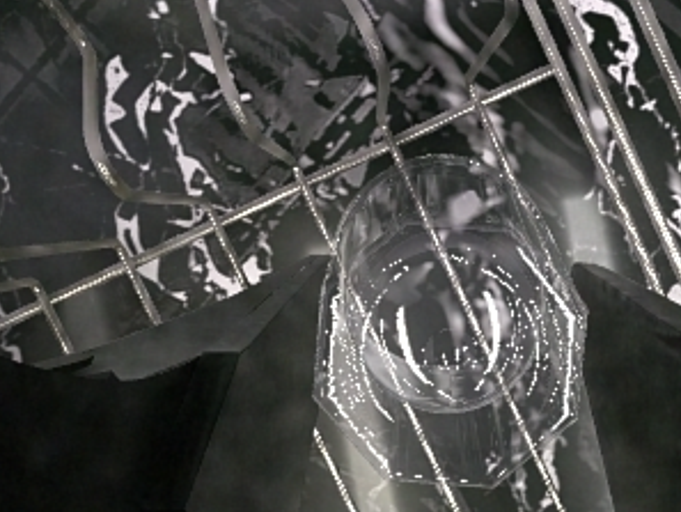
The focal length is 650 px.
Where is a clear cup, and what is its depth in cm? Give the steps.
Location: (503, 334)
Opposite edges: (319, 310), (584, 330)
Size in the image = sqrt((584 - 319)^2 + (330 - 310)^2) = 266 px
Real size: about 4.4 cm
Distance from the camera = focal length * real size / size in the image = 650 * 4.4 / 266 = 10.8 cm
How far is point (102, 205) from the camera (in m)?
0.234
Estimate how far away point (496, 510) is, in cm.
23.9
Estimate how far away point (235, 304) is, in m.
0.092
